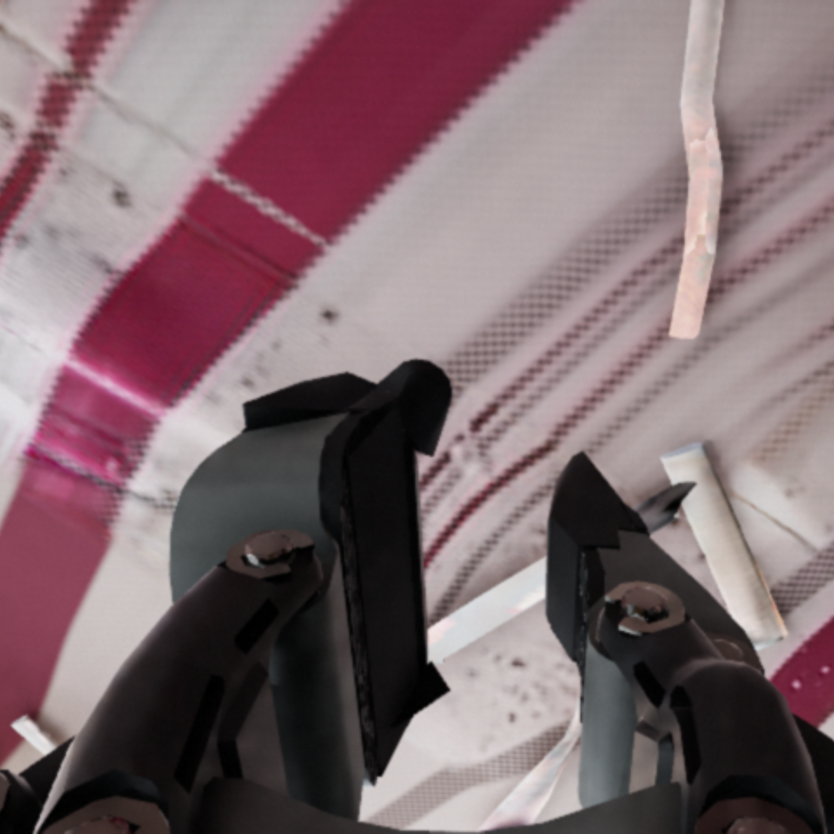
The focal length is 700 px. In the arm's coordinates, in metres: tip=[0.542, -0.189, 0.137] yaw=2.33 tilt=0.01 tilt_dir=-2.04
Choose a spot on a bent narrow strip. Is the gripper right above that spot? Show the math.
Bent narrow strip: pixel (687, 310)
Spot straight below the gripper: (504, 412)
Error right in the picture ~ 0.040 m
Error up in the picture ~ 0.027 m
Picture right, in the arm's axes = (cos(yaw), sin(yaw)) = (cos(2.33), sin(2.33)) = (-0.688, 0.725)
Picture up, in the arm's axes = (-sin(yaw), cos(yaw)) = (-0.725, -0.688)
Move = error right * picture right + error up * picture up = 0.040 * (-0.688, 0.725) + 0.027 * (-0.725, -0.688) = (-0.047, 0.010) m
Goal = tip + move = (0.542, -0.189) + (-0.047, 0.010) = (0.495, -0.179) m
Length of the move = sqrt((-0.047)**2 + 0.010**2) = 0.048 m
Lined up (within 0.02 m)? 0.048 >= 0.02, so no
